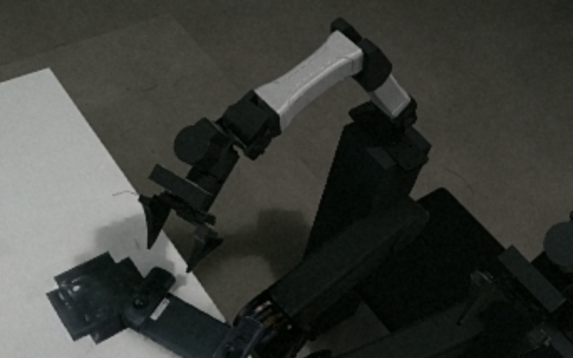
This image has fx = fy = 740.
The depth of the black controller located at (225, 352) is 1.22 m.
The distance between the camera and the point at (233, 173) comes out to 2.46 m.
Going straight from the point at (233, 173) to the point at (91, 14) covers 0.92 m.
From the black controller located at (225, 352) to the point at (235, 228) it is 1.12 m.
The image puts the point at (225, 96) at a depth of 2.68 m.
